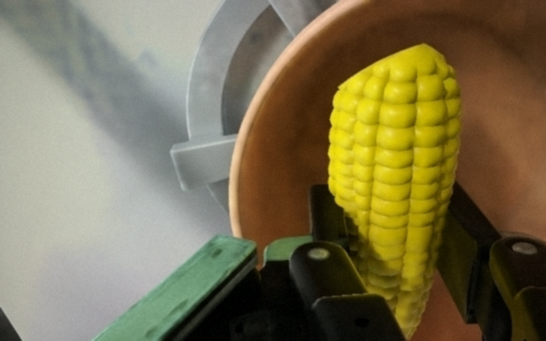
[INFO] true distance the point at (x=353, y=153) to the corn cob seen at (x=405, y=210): 0.018 m.
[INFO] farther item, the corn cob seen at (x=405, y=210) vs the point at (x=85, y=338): The point at (x=85, y=338).
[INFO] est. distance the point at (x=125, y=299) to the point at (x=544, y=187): 0.176 m.
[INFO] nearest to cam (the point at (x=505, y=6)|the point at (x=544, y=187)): The point at (x=505, y=6).
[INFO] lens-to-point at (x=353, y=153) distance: 0.143 m.
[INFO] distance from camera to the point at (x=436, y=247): 0.157 m.
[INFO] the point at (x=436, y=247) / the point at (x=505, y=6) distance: 0.075 m.
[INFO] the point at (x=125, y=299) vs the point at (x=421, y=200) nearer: The point at (x=421, y=200).
